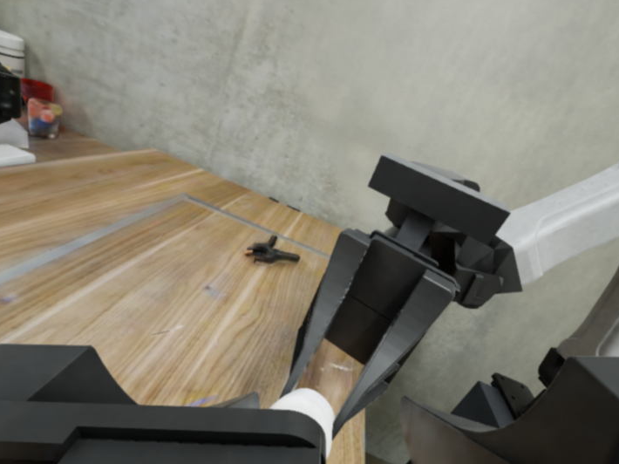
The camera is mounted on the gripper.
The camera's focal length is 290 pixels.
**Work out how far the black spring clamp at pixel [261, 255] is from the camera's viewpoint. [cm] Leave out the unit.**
60.7

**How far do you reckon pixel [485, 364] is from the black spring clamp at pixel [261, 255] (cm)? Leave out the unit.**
90.6

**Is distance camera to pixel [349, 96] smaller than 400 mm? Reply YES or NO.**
NO

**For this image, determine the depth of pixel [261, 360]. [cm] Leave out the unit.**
39.1

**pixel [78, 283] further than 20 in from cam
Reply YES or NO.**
NO

